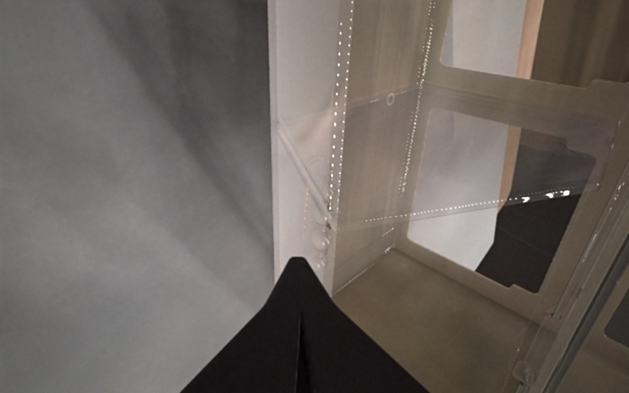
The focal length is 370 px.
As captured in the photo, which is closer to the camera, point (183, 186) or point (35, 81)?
point (35, 81)

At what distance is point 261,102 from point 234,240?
0.064 meters

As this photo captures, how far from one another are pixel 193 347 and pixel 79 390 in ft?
0.159

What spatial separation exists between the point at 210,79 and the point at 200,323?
112mm

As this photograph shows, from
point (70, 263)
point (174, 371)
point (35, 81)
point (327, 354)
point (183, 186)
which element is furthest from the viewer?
point (174, 371)

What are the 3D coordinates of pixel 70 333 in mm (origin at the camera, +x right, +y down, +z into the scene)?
(-85, 48, 130)

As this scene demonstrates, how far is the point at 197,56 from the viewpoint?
12.6cm

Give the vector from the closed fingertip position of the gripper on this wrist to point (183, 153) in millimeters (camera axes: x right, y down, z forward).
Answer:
(-43, -39, 21)

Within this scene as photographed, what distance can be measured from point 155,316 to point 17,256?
59 mm

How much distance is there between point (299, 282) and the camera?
0.090 meters

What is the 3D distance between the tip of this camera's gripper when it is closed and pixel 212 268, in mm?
67

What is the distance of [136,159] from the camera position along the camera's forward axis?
0.408 ft

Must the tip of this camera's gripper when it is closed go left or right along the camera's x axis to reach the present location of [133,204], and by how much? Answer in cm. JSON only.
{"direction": "left", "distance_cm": 5.8}

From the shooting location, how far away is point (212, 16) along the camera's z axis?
125 millimetres

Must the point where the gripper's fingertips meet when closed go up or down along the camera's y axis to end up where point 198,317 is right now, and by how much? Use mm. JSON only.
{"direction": "down", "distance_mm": 33}

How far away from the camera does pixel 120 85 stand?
0.112 m

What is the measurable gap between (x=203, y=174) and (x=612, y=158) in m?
0.191

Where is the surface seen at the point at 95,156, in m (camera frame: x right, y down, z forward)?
(-0.068, -0.012, 0.115)

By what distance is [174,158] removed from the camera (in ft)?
0.440

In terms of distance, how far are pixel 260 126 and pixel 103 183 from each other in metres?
0.064

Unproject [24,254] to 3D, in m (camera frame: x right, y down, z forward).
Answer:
(-0.086, 0.017, 0.110)

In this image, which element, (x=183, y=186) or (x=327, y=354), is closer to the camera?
(x=327, y=354)

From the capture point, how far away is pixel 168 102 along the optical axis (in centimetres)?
12.5

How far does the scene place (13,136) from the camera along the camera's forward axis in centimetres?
9.8

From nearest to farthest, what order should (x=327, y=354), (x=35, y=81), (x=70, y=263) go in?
1. (x=327, y=354)
2. (x=35, y=81)
3. (x=70, y=263)

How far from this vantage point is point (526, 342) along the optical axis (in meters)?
0.222

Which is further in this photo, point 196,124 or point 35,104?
point 196,124
